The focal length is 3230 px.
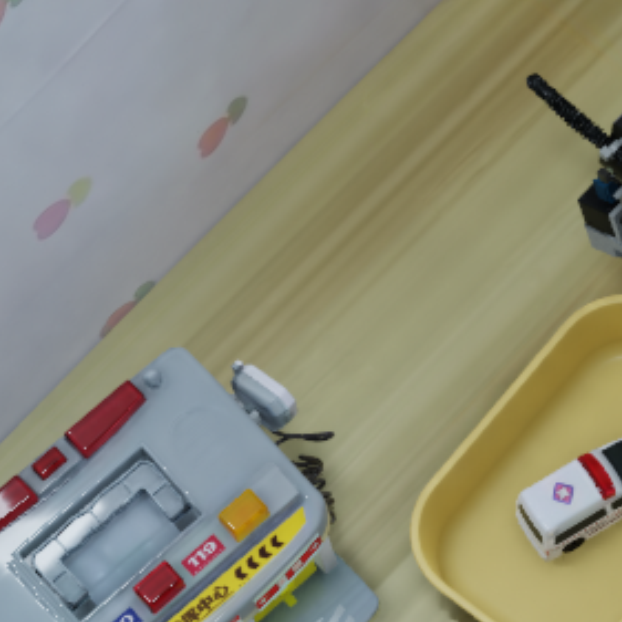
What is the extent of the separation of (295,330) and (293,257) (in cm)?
5.6

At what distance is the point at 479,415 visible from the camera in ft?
7.16

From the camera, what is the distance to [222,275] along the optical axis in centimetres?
225.2

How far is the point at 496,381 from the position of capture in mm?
2191

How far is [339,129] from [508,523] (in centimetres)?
32.6

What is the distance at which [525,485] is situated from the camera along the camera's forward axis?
215.2 cm

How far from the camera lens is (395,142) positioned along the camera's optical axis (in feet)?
7.47

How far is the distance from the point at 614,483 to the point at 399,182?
0.963 feet

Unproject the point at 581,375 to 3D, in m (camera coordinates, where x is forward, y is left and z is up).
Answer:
(2.175, -0.182, -0.043)

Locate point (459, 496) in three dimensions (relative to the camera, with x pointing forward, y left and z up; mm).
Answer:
(2135, -98, -123)

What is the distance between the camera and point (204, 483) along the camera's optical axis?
203.4 cm

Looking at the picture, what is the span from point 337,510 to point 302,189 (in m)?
0.24

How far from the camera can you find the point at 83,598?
2.02 metres

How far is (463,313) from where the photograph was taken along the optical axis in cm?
221.6
